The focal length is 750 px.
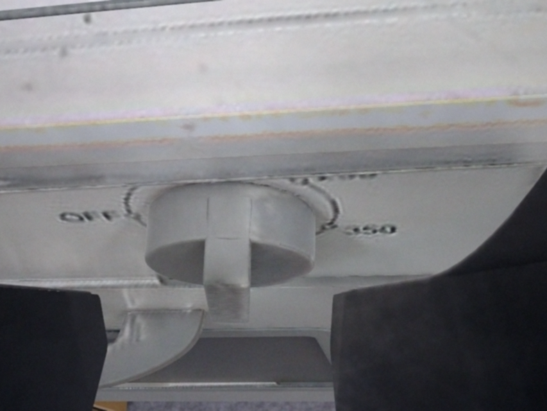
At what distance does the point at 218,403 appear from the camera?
0.743 m

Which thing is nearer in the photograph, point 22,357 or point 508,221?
point 508,221

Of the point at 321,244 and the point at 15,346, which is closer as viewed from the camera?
the point at 15,346

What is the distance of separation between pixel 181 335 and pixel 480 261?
0.736ft

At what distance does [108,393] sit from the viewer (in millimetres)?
501

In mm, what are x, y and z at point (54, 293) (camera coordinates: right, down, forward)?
(-28, 11, 94)

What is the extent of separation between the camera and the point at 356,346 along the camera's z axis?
0.090 meters

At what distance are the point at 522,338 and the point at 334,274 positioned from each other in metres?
0.196

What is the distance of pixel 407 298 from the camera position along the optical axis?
6.3 centimetres

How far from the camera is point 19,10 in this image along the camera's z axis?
0.093m

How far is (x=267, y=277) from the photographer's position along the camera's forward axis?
18.7 cm

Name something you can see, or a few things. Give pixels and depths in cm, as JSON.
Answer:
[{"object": "oven knob", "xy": [262, 228], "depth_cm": 16.2}]

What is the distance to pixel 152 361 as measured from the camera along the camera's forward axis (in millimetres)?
261

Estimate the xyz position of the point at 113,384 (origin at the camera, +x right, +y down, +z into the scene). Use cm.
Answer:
(-5.6, 6.3, 26.2)

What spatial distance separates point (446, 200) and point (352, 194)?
0.022m

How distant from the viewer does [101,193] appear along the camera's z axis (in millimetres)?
173

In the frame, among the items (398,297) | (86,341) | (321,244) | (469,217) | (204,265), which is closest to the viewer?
(398,297)
